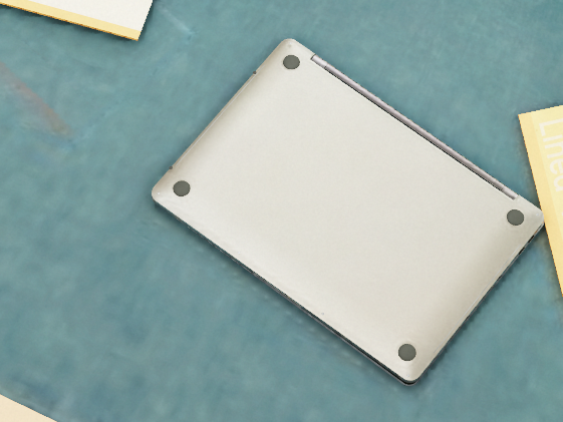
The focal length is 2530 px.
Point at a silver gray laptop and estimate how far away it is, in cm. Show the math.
Pixel: (297, 127)
Endpoints: (219, 112), (480, 303)
Apparent size = √((480 − 219)² + (303 − 112)²) = 323 px
Actual size ≈ 30.3 cm
Distance from the camera = focal length × actual size / apparent size = 2530 × 30.3 / 323 = 237.3 cm
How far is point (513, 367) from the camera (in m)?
2.262
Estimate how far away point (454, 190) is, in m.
2.326
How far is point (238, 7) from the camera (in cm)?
243.8
